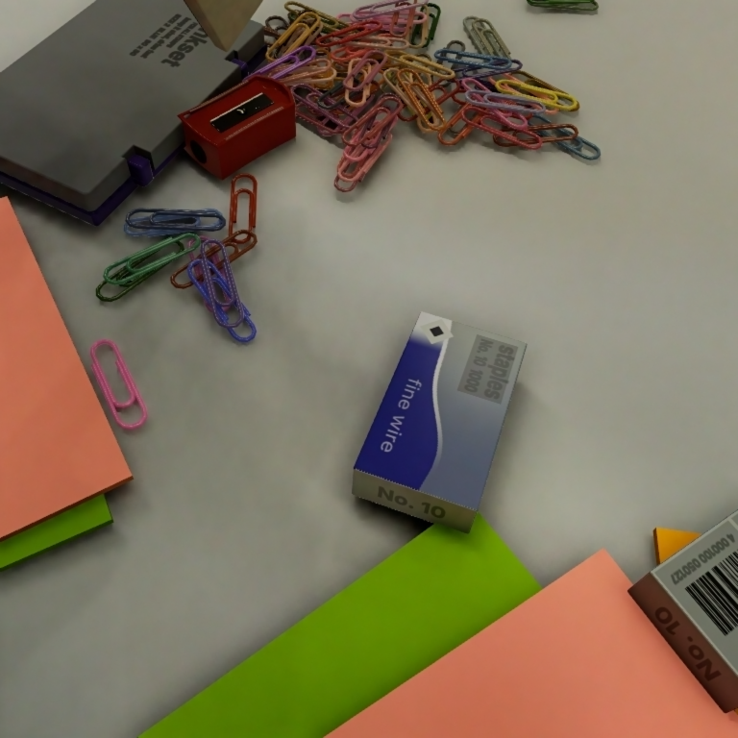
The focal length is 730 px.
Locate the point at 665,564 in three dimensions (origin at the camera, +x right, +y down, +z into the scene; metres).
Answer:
(0.062, 0.041, 0.151)

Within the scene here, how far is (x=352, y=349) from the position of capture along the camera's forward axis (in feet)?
0.655

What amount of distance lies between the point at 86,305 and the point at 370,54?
0.134m

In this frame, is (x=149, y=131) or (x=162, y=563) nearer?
(x=162, y=563)

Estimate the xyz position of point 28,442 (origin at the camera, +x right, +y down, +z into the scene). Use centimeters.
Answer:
(-8.1, 1.8, 17.3)

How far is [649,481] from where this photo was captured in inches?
7.23

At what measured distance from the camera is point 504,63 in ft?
0.869

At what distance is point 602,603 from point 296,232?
0.134 metres

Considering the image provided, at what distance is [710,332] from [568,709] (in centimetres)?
11.8

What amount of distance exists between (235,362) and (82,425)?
0.137 feet

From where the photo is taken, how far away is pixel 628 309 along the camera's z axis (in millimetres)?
213

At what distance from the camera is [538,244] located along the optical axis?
22.5 cm

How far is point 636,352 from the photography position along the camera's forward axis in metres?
0.205

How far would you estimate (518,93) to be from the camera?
25.4 cm

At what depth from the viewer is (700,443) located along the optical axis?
0.191 metres

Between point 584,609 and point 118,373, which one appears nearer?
point 584,609

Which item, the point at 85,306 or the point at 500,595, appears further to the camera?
the point at 85,306
